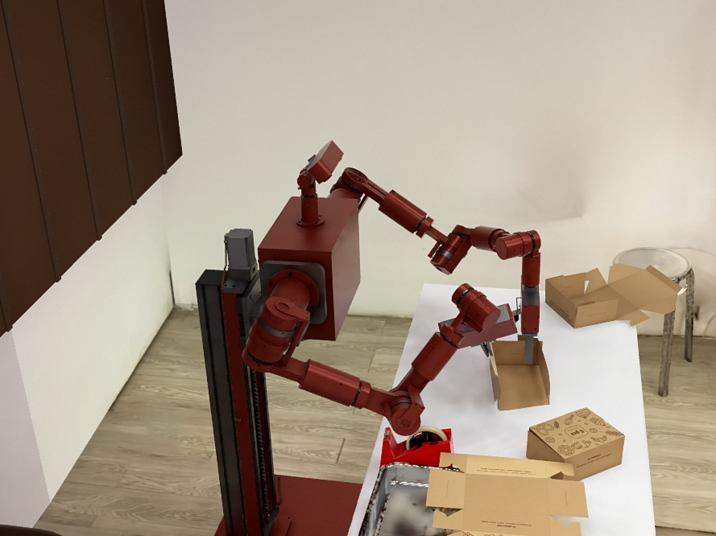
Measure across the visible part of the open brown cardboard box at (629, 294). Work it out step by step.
True span ≈ 35.9 cm
Opposite edges: (545, 297), (678, 293)
Apparent span = √((678 − 545)² + (297 − 293)²) = 133 px
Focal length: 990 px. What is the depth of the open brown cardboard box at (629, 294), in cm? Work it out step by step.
Depth = focal length × true span / apparent span = 990 × 35.9 / 133 = 267.2 cm
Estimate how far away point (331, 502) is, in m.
2.91
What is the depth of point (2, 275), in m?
2.93
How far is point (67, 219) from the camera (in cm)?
329.7
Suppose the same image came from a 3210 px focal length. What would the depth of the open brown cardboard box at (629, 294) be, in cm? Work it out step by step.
Depth = focal length × true span / apparent span = 3210 × 35.9 / 133 = 866.5 cm
